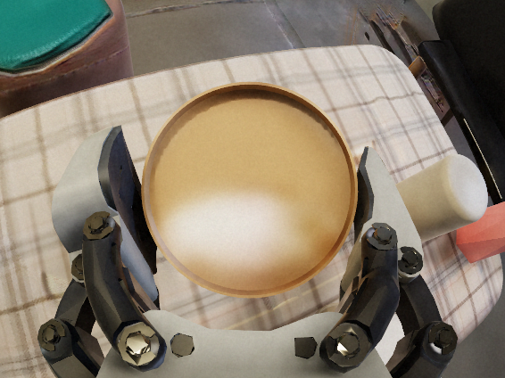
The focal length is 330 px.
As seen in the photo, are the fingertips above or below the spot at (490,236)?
above
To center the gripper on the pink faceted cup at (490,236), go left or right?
right
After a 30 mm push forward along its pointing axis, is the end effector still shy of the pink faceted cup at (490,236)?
yes
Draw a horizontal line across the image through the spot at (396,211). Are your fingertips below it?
no
